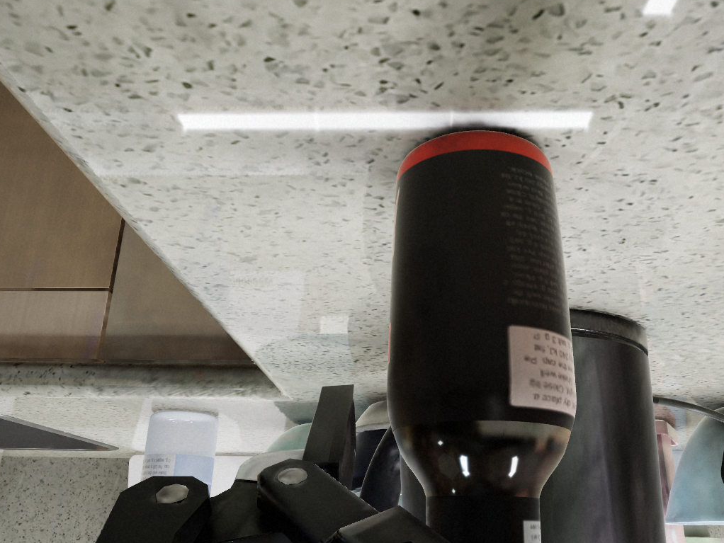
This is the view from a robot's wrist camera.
(1) Depth-wise, point (375, 204) or the small dark sauce bottle at pixel (491, 473): which comes first?
Solution: the small dark sauce bottle at pixel (491, 473)
(2) Range to point (615, 134)?
Solution: about 19.5 centimetres
(3) depth from camera for point (528, 476)
Solution: about 16.6 centimetres
(4) Does point (654, 476) or point (414, 525) sit farther from the camera?
Solution: point (654, 476)
(5) what is distance of point (226, 342) to the camera
Solution: about 66.5 centimetres
(6) How much distance separates the camera from point (349, 486)?
Solution: about 13.6 centimetres
